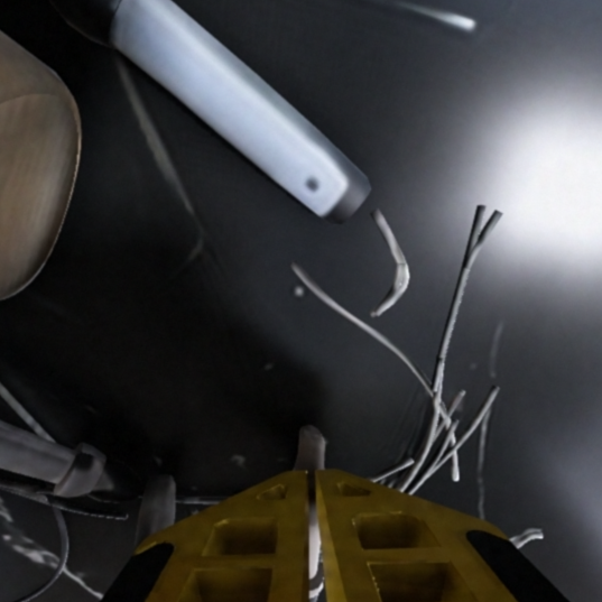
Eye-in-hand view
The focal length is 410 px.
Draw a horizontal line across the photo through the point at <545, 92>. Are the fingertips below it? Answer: Yes.
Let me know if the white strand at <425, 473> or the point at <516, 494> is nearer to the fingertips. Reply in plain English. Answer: Should be the white strand at <425, 473>.
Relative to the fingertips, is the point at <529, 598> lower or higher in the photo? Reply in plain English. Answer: The point at <529, 598> is lower in the photo.
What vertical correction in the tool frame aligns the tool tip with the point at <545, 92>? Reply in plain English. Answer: Jog 76 mm up.
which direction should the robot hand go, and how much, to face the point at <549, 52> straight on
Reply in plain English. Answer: Just 32 mm right and 80 mm up.
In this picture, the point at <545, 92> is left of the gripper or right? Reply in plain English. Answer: Looks like right.
